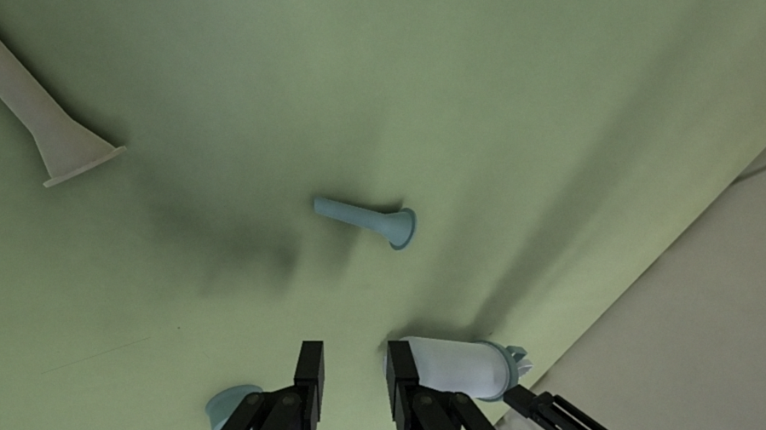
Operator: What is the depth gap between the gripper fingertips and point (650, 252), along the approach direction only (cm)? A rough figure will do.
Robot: About 23 cm.
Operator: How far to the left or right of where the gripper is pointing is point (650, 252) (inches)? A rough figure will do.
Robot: Best guess: 13 in right.
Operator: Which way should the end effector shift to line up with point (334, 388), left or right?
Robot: I'm going with left.
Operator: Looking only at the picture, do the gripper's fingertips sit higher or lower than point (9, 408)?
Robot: In the picture, the gripper's fingertips appear higher than point (9, 408).
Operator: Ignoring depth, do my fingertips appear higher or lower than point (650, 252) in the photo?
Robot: In the photo, the fingertips appear lower than point (650, 252).
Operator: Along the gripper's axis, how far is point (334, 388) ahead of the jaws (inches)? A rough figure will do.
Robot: 4 in in the pointing direction.
